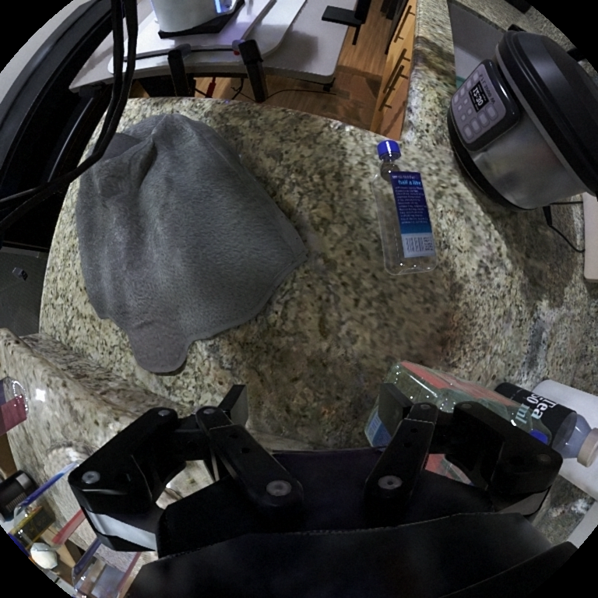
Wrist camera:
| farther from viewpoint the surface at <267, 434> vs the surface at <76, 127> | The surface at <76, 127> |
| depth to the grey towel @ <143, 219> | 11.2 in |
| true distance the surface at <329, 157> to the grey towel @ <143, 219> | 10.5 in |
